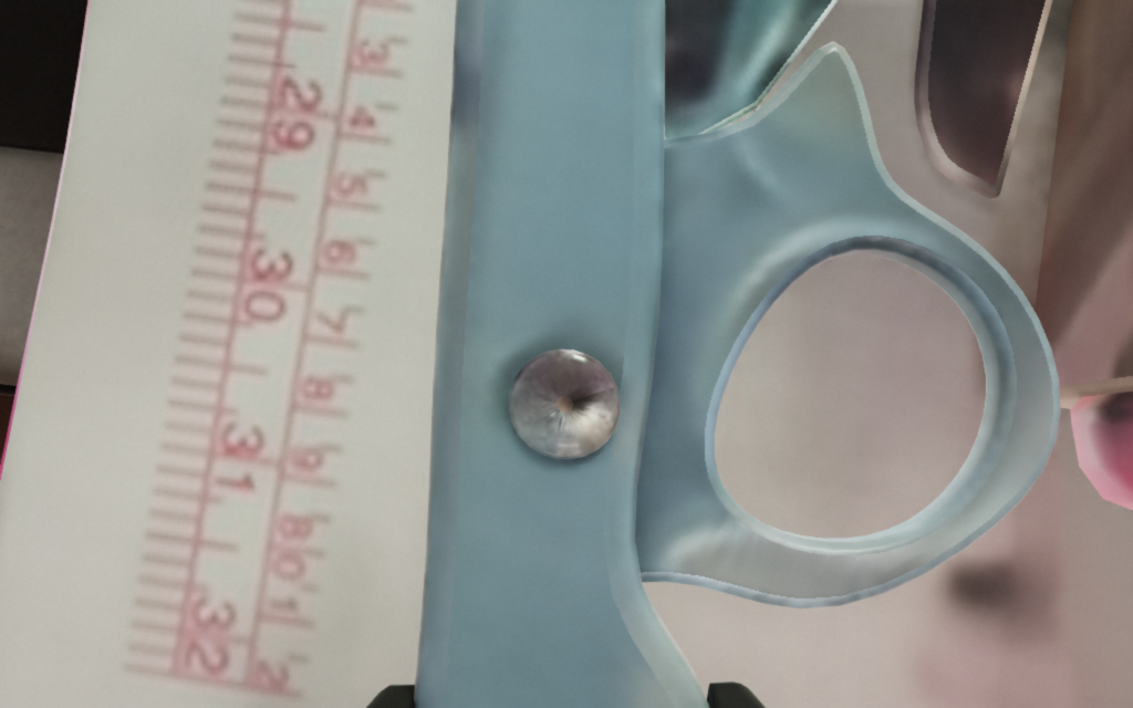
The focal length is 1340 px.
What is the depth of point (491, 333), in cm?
10.7
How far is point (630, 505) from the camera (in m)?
0.107
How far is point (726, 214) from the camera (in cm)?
11.1
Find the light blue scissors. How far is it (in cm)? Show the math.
Pixel: (562, 358)
Edge pixels: (435, 354), (1052, 354)
Size in pixels = 1052 - 435 = 617 px
Physical size ≈ 5.0 cm
Depth = focal length × physical size / size in pixels = 1340 × 5.0 / 617 = 10.9 cm
